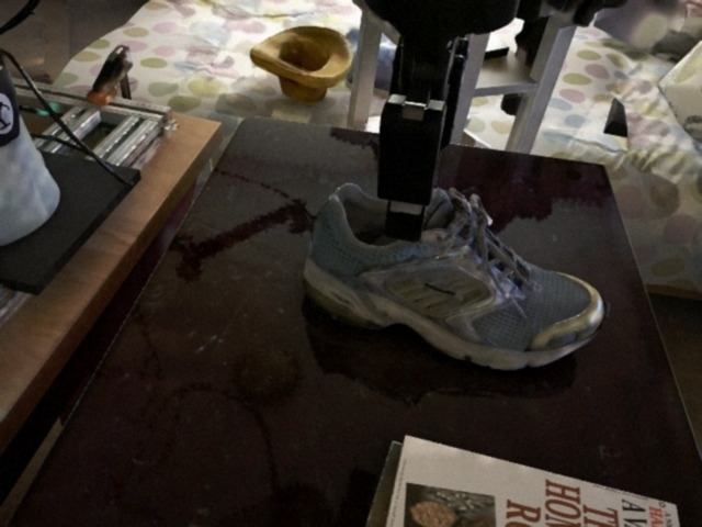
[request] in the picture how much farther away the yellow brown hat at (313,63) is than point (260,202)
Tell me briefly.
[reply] 108.4 cm.
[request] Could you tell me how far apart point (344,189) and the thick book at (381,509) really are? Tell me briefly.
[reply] Just about 26.1 cm.
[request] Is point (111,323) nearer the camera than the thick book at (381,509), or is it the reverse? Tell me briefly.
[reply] I'd say the thick book at (381,509).
